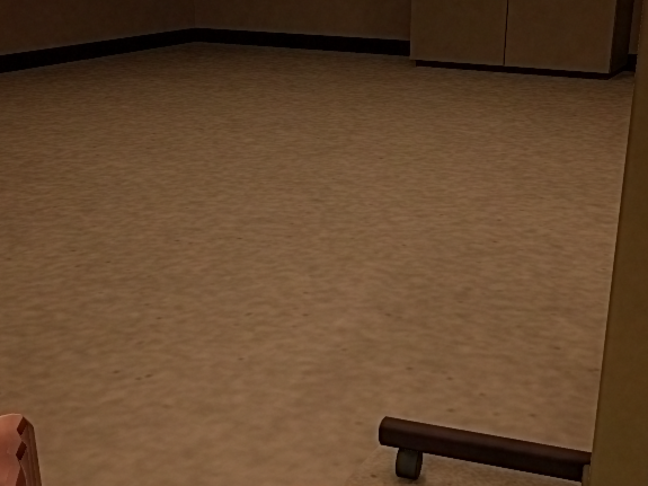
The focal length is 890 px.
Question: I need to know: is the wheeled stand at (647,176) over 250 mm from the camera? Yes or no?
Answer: Yes.

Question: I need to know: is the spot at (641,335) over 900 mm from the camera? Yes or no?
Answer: No.

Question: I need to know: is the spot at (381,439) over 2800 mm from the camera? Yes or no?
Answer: No.

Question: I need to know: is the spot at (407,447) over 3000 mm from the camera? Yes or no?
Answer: No.

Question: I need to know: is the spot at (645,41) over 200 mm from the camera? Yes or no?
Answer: Yes.

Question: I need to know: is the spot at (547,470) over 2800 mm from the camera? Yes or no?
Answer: No.

